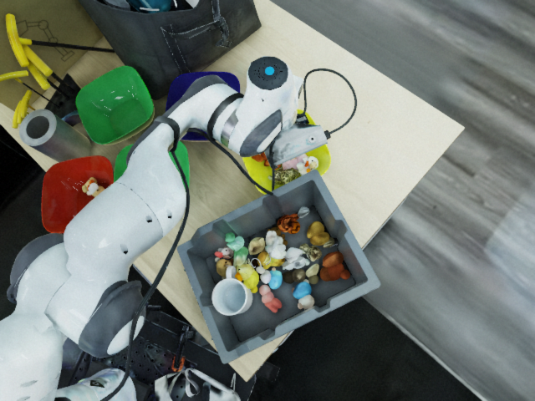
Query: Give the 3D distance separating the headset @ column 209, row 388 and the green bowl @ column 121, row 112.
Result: 0.786 m
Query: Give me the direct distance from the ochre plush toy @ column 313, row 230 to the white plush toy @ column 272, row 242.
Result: 0.101 m
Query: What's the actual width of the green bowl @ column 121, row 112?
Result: 0.195 m
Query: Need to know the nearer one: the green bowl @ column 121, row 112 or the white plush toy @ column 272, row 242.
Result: The white plush toy
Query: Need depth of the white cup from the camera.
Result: 0.957 m
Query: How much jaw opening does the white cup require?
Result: 0.081 m
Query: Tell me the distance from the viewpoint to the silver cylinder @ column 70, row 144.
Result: 1.068 m
